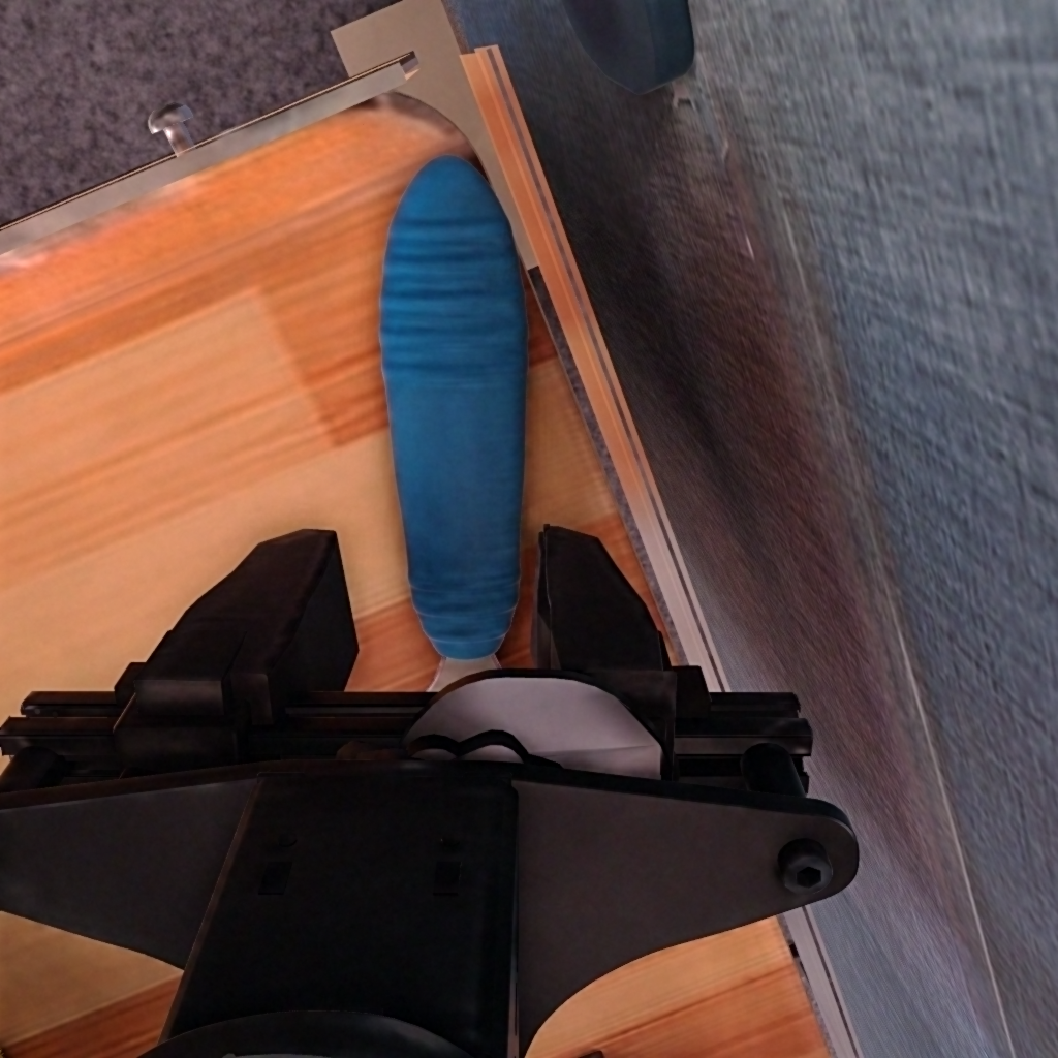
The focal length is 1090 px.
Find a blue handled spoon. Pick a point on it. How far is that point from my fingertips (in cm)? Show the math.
Where the fingertips would meet: pixel (443, 592), depth ~ 18.1 cm
Blue handled spoon: pixel (467, 315), depth ~ 16.8 cm
Forward = object depth - fingertip depth = 16.8 - 18.1 = -1.3 cm
Right of the fingertips ~ 0.5 cm
Down from the fingertips ~ -4.3 cm
Straight-line distance = sqrt(forward**2 + right**2 + down**2) = sqrt((-1.3)**2 + 0.5**2 + (-4.3)**2) = 4.5 cm
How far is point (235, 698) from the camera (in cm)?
13.6
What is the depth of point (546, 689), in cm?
12.3
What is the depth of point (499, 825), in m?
0.11
